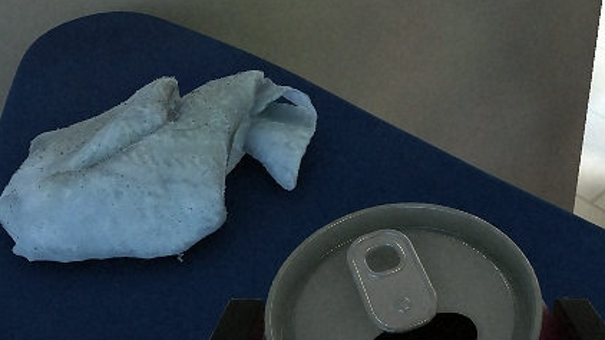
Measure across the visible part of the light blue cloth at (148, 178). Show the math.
Real span: about 15.4 cm
Opposite edges: (15, 242), (310, 102)
Span in the image = sqrt((310 - 15)^2 + (242 - 102)^2) = 327 px
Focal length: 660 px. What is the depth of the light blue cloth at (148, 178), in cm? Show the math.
Distance from the camera = focal length * real span / span in the image = 660 * 15.4 / 327 = 31.1 cm
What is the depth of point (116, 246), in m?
0.29
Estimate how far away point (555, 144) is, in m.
1.11
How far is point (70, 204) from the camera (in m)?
0.27
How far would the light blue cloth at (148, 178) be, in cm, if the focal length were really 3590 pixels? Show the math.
Distance from the camera = focal length * real span / span in the image = 3590 * 15.4 / 327 = 169.1 cm
